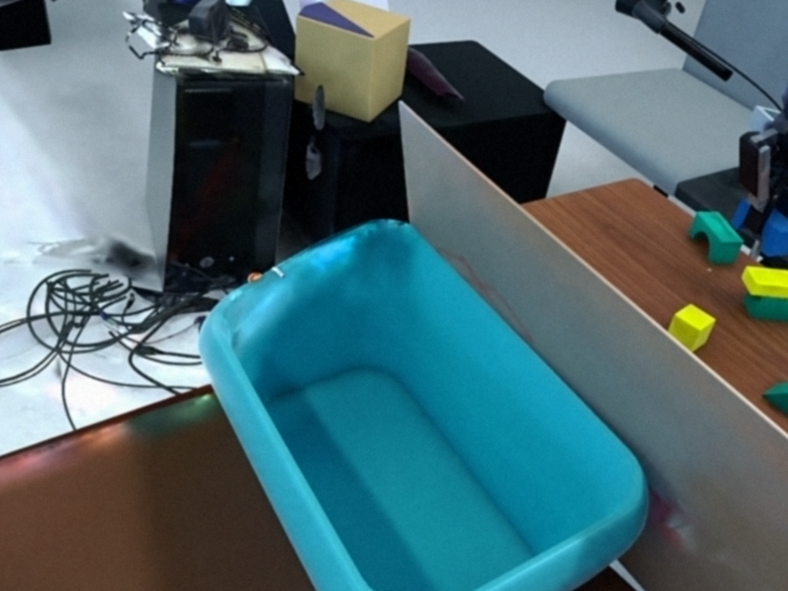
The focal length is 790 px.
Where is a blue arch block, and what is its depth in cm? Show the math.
Position in the image: (780, 227)
Endpoints: (767, 256), (787, 218)
Apparent span = sqrt((787 - 767)**2 + (256 - 218)**2) = 43 px
True span ~ 4.3 cm
Depth = focal length * true span / apparent span = 790 * 4.3 / 43 = 79.0 cm
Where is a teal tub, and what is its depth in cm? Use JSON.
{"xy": [380, 370], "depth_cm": 85.0}
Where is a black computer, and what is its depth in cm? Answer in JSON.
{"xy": [206, 160], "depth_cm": 162.1}
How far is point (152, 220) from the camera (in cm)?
194.5
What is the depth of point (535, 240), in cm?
57.5
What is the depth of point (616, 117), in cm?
182.1
